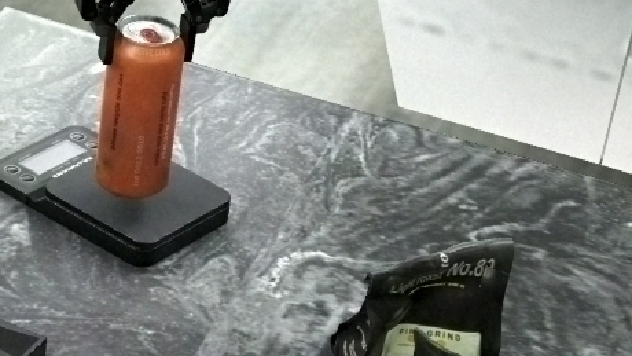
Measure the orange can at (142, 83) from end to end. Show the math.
Actual span ~ 16.3 cm
Edge pixels: (128, 199), (151, 15)
Apparent span = sqrt((151 - 128)**2 + (199 - 15)**2) = 185 px
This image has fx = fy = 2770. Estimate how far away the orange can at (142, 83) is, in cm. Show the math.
Depth = focal length * actual span / apparent span = 2770 * 16.3 / 185 = 244.1 cm
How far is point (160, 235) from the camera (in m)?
2.43
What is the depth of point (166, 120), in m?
2.40
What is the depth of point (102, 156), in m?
2.42
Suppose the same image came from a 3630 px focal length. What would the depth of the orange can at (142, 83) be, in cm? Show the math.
Depth = focal length * actual span / apparent span = 3630 * 16.3 / 185 = 319.8 cm
